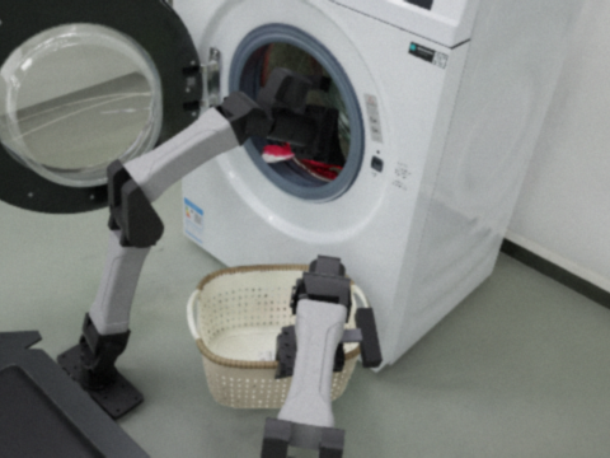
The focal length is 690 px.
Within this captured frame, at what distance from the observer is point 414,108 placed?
3.445ft

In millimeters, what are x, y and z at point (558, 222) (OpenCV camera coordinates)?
(608, -17, 1656)

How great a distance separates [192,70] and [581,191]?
917mm

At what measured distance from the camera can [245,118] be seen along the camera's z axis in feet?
3.712

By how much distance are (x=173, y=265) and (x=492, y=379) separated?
766 millimetres

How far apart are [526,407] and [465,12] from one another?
83.3cm

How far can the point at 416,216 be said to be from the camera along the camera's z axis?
1159 mm

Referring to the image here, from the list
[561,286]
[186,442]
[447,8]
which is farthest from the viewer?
[561,286]

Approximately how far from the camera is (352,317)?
1.263m

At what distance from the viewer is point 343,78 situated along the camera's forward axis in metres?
1.140

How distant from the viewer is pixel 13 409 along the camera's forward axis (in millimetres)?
938

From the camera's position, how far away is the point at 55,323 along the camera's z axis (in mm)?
1449

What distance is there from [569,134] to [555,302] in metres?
0.405

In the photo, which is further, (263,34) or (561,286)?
(561,286)

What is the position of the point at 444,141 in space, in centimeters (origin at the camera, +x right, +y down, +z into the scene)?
(22.2, -13.9, 109.8)

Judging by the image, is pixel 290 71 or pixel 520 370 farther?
pixel 520 370

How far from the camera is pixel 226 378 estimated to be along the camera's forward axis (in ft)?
3.728
